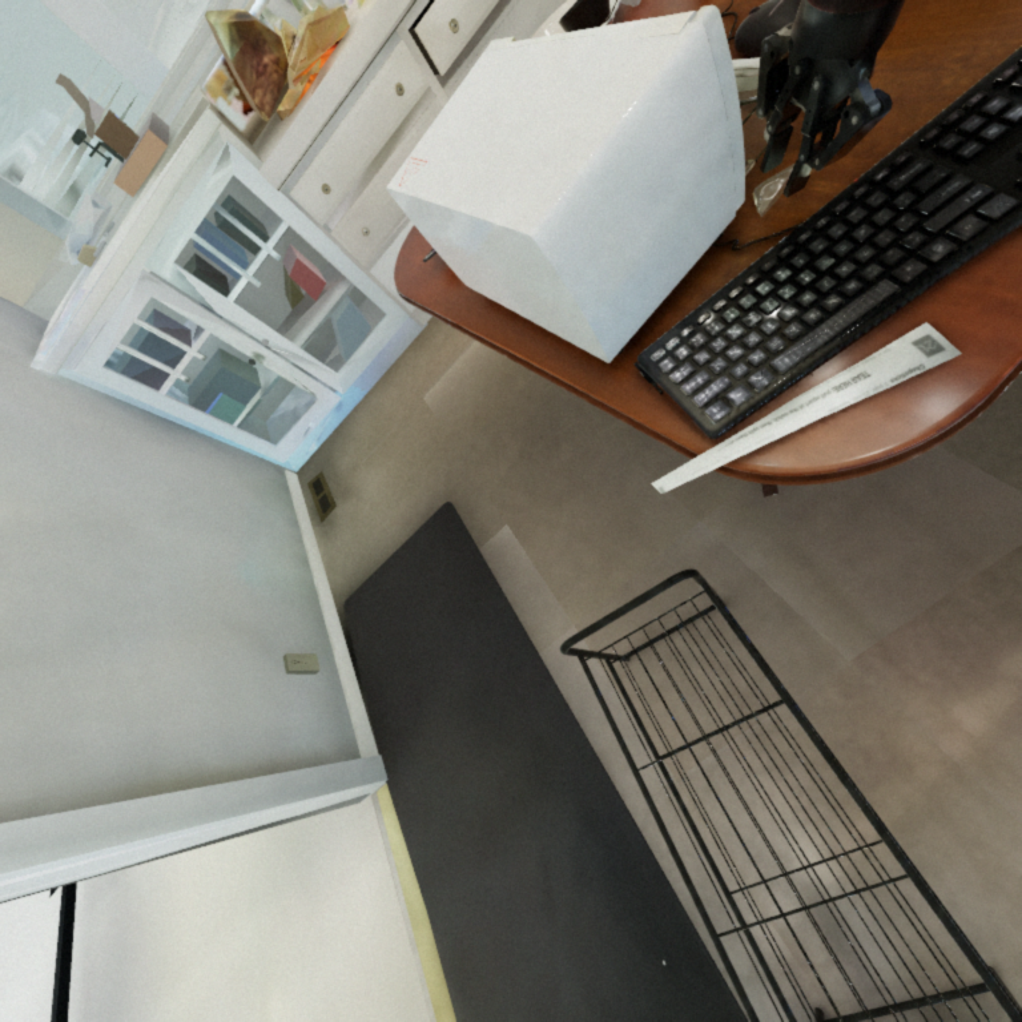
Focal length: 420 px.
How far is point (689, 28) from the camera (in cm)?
33.9
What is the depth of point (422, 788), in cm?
135.4
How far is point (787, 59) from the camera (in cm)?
39.8
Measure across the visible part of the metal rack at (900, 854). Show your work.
Physical size ≈ 30.7 cm
Edge pixels: (694, 903), (855, 785)
Apparent size = sqrt((855 - 694)^2 + (903 - 785)^2) = 200 px
